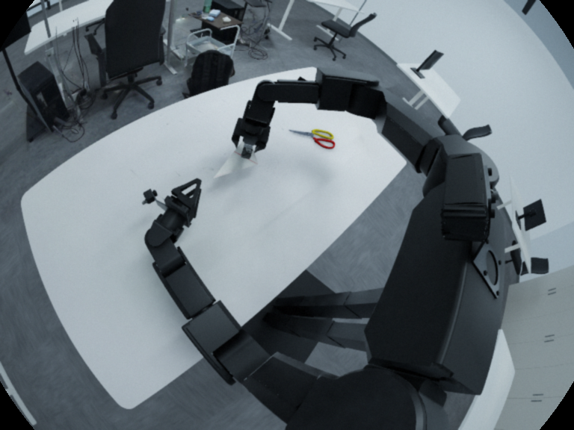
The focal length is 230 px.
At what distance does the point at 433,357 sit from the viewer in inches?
4.79

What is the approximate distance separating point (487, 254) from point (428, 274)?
82 mm

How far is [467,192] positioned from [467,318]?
10.7 cm

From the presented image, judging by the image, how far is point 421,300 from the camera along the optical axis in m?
0.18

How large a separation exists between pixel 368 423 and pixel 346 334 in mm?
357

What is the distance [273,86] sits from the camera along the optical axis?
487 millimetres

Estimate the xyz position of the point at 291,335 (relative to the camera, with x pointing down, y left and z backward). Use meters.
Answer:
(0.640, -0.026, -1.097)

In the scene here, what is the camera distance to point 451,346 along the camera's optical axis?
122 mm

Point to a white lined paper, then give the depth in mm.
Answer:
[235,160], 680 mm

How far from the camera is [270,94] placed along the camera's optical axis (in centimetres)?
49.9

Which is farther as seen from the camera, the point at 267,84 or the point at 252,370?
the point at 267,84

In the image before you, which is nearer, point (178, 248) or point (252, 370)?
point (252, 370)

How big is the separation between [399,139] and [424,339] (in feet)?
1.24

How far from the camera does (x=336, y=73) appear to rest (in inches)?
18.92

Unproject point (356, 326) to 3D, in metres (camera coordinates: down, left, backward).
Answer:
(0.242, -0.150, -0.440)

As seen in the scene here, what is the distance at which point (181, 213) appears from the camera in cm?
48.5

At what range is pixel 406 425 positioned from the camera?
0.09 m

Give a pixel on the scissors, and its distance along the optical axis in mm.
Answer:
(320, 144), 913 mm

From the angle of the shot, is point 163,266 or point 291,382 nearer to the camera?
point 291,382
